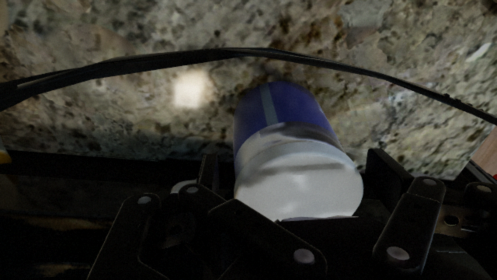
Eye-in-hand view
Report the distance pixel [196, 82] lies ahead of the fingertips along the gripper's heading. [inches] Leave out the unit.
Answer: 1.3
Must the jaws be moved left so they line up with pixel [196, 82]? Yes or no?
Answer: yes
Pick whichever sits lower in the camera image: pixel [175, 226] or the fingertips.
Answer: pixel [175, 226]
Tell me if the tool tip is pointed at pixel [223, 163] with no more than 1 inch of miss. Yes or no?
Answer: no
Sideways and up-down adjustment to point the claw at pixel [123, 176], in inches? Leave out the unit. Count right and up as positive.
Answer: [-4.6, -1.1]
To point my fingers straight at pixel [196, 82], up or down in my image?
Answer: up
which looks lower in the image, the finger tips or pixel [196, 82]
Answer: the finger tips
